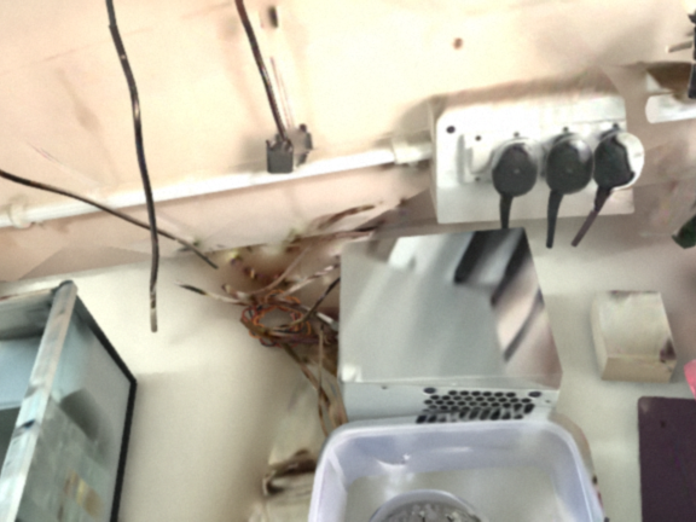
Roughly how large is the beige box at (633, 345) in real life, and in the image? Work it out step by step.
Real span ≈ 7.7 cm
Edge pixels: (633, 290), (633, 381)
Span in pixels = 381 − 290 = 91 px
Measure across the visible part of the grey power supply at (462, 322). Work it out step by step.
Real span ≈ 15.1 cm
Edge pixels: (338, 330), (548, 318)
Span in pixels = √((548 − 338)² + (330 − 318)²) = 210 px
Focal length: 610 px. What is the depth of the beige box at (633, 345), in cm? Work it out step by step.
Distance from the camera = focal length × real span / span in pixels = 610 × 7.7 / 91 = 51.6 cm
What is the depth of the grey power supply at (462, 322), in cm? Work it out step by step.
Distance from the camera = focal length × real span / span in pixels = 610 × 15.1 / 210 = 43.9 cm
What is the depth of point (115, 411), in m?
0.562
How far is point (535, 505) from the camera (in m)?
0.450
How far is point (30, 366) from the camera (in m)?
0.504
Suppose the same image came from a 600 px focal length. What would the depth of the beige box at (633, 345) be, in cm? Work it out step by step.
Distance from the camera = focal length × real span / span in pixels = 600 × 7.7 / 91 = 50.8 cm
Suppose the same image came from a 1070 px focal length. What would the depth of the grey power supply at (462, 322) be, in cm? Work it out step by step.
Distance from the camera = focal length × real span / span in pixels = 1070 × 15.1 / 210 = 76.9 cm
